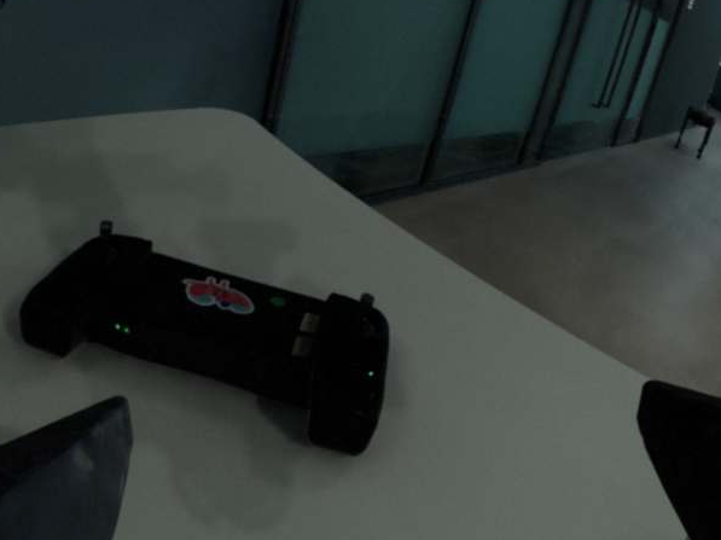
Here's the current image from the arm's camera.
Compared with the fingertips, the black remote control at (336,349) sits off to the side by 0.005 m left.
Of the point at (262,301) and the point at (34,278), the manipulator's fingertips sit nearer to the point at (262,301).
Ignoring sideways offset, the black remote control at (336,349) is ahead of the fingertips along the tool axis by 0.219 m.
